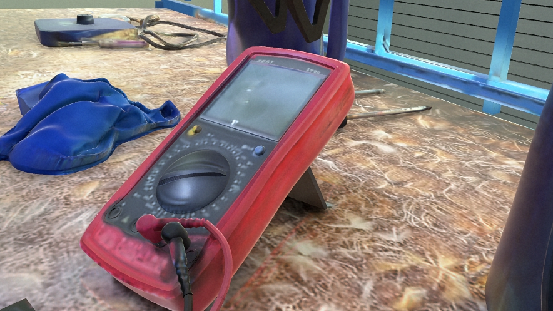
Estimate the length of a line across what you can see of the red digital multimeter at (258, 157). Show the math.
True span ≈ 17.2 cm
Endpoints: (137, 293), (344, 62)
Span in the image = √((344 − 137)² + (293 − 62)²) = 310 px
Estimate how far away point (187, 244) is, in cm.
21.5
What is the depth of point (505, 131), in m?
0.538
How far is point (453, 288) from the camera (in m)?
0.267
